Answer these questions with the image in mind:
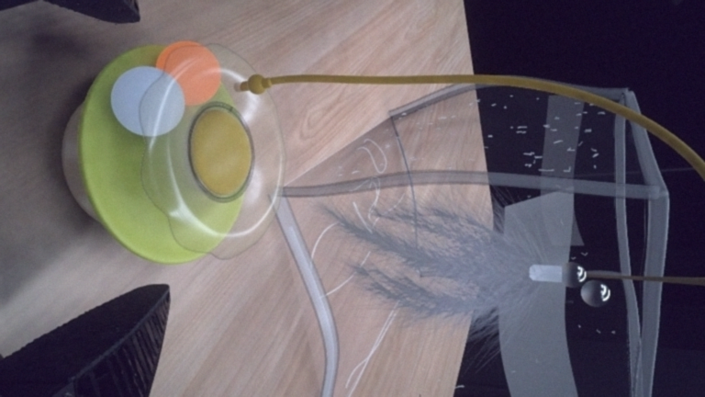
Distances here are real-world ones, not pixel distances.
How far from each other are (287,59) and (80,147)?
193mm

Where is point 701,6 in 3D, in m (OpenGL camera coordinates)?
(1.128, 0.618, -1.607)

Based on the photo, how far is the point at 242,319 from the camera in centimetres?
28.6

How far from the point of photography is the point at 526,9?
1788mm

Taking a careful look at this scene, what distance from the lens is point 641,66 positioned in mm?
1710

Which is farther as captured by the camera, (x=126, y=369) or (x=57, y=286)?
(x=57, y=286)

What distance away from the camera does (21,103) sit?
6.99 inches

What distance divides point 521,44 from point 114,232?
6.303 ft

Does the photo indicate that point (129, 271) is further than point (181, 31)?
No

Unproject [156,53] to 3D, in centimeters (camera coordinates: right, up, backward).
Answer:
(-7.6, 5.6, -19.4)

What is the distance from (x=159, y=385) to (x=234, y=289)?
65 millimetres

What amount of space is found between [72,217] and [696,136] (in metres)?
1.964

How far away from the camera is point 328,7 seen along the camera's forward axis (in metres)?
0.389

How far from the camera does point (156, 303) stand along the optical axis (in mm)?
161

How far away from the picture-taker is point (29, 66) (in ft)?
0.592

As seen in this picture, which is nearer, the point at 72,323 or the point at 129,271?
the point at 72,323

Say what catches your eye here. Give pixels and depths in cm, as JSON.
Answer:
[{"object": "yellow-green cat toy", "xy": [175, 187], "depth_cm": 16.5}]

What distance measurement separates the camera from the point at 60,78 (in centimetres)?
19.1
